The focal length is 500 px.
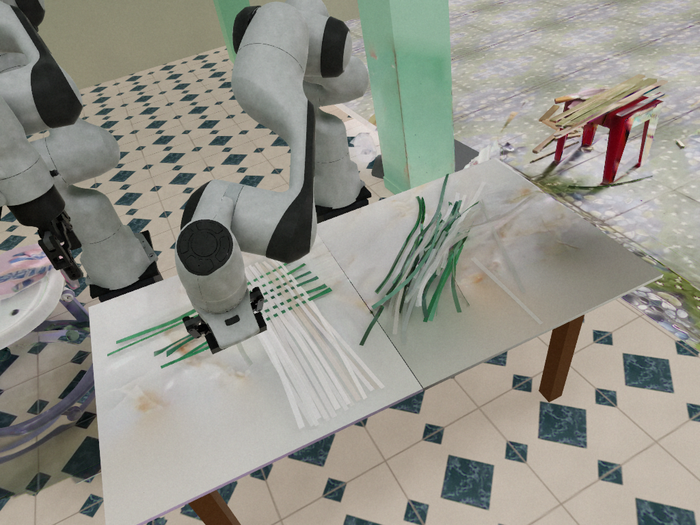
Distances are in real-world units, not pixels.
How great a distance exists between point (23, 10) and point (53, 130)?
0.763 ft

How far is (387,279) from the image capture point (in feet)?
3.837

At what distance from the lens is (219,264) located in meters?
0.617

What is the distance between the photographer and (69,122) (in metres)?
0.809

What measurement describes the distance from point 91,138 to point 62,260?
1.208 ft

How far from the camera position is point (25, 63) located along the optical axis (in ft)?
3.428

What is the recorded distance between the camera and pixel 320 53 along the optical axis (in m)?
0.873

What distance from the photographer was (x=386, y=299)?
111.0 cm

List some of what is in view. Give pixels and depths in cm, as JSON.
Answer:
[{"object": "bamboo slat", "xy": [584, 117], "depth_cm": 220.6}]

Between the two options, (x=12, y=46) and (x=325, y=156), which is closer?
(x=12, y=46)

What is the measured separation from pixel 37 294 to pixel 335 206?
1012 millimetres

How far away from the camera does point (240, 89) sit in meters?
0.754

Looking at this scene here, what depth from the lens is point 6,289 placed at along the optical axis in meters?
1.557

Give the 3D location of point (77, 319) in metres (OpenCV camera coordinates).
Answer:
(-1.013, 0.212, 1.850)

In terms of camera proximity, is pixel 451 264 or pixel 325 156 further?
pixel 325 156

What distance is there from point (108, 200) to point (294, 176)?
680 millimetres

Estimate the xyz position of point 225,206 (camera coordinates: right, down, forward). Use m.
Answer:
(-0.167, -0.076, 0.668)
